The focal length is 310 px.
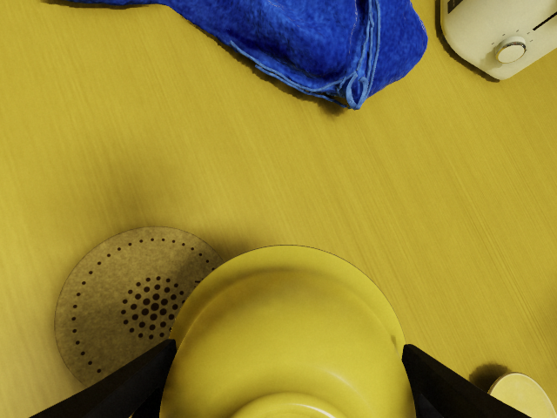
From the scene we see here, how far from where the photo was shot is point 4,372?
0.506ft

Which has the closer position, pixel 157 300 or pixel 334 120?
pixel 157 300

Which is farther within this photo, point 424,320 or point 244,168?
point 424,320

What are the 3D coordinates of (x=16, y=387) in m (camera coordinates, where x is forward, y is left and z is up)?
(0.154, 0.126, -0.086)

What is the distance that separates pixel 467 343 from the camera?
0.27m

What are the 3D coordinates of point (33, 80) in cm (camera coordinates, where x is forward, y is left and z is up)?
(19.4, 14.9, 7.8)

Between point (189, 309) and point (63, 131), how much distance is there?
0.492ft

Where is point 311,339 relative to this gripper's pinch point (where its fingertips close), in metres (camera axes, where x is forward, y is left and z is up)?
(-0.036, -0.004, 0.021)

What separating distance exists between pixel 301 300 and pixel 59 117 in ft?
0.64

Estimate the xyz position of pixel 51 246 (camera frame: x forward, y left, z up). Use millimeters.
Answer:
(175, 124, -20)

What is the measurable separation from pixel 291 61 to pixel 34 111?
171 mm

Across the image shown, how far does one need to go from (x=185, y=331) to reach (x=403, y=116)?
0.30 m

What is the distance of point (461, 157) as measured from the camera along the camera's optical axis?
33.8cm

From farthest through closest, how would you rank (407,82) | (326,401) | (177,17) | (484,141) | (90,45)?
(484,141)
(407,82)
(177,17)
(90,45)
(326,401)

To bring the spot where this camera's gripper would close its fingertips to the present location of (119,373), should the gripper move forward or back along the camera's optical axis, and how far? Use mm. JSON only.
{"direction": "back", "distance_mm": 27}

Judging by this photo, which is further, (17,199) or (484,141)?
(484,141)

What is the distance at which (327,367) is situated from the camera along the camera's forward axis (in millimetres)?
69

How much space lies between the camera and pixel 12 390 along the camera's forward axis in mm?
153

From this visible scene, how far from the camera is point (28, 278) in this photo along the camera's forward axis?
167 millimetres

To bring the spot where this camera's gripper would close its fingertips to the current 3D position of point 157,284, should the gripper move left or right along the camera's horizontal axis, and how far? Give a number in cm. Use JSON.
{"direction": "left", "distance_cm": 7.4}

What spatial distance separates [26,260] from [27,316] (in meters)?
0.03

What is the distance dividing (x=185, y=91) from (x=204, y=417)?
0.22 meters

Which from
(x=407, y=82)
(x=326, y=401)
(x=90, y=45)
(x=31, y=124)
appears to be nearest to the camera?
(x=326, y=401)

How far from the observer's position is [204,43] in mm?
249

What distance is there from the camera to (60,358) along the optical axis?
16.3 centimetres

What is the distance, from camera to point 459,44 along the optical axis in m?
0.36

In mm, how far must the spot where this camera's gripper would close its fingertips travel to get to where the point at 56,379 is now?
132
